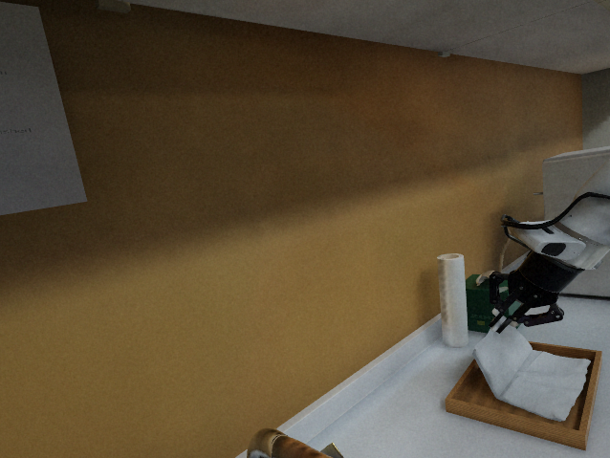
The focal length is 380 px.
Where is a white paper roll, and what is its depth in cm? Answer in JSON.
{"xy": [456, 326], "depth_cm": 88.2}
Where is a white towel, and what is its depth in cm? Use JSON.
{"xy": [506, 362], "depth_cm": 71.4}
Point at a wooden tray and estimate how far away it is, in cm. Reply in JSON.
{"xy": [504, 417], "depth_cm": 61.0}
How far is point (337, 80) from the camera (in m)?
0.71
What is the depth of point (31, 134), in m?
0.40
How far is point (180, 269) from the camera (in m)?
0.52
